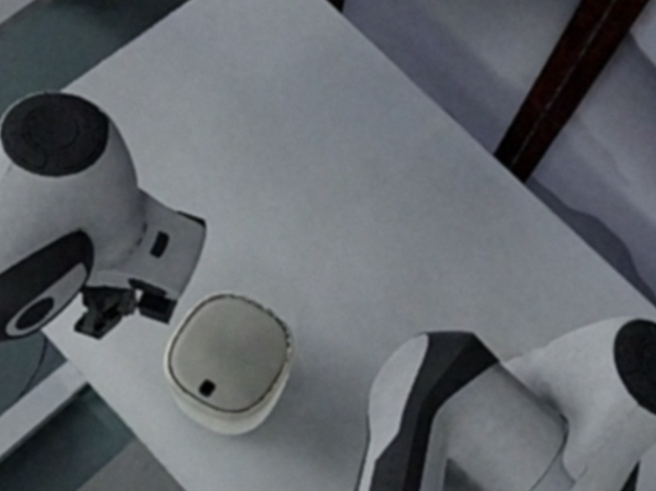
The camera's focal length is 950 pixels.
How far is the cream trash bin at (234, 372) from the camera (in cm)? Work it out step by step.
True size ~ 15.4 cm
Edges: (197, 422), (257, 301)
Size in the image = sqrt((257 - 197)**2 + (422 - 301)**2) = 135 px
Depth = focal length * true size / size in the image = 950 * 15.4 / 135 = 108.4 cm
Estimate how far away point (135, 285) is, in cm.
75.5
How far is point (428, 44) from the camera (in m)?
1.703
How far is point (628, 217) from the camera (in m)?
1.573
